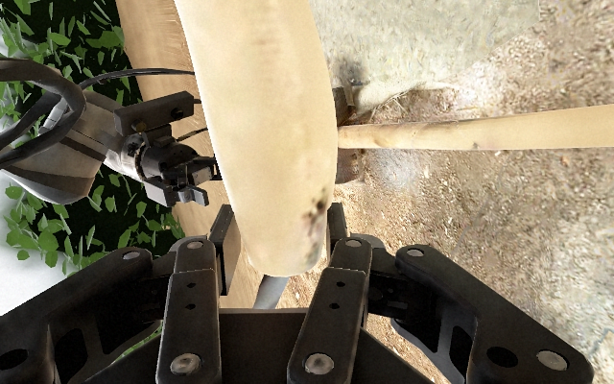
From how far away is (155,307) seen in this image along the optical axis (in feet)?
0.42

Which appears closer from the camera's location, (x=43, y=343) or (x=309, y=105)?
(x=43, y=343)

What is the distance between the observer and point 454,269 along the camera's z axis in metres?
0.12

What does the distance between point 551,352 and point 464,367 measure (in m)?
0.03

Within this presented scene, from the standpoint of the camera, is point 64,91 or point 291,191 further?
point 291,191

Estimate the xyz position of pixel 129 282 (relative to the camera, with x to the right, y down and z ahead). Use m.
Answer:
(-0.053, 0.027, 0.122)

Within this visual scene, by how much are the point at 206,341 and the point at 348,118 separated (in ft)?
2.37

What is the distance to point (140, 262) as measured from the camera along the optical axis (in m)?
0.12

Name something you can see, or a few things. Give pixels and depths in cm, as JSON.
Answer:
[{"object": "sledgehammer", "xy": [548, 128], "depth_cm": 41.5}]

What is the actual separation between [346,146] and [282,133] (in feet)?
2.02

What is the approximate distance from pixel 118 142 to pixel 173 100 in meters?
0.12

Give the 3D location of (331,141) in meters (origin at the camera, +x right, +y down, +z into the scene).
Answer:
(0.009, -0.018, 0.151)

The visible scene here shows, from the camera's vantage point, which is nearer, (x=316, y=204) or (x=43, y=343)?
(x=43, y=343)

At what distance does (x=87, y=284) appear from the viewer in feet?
0.36

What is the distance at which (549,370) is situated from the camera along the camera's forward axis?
8.1 centimetres

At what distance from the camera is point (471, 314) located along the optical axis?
10.0 cm

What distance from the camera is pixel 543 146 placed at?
430 millimetres

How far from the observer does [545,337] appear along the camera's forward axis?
0.294 ft
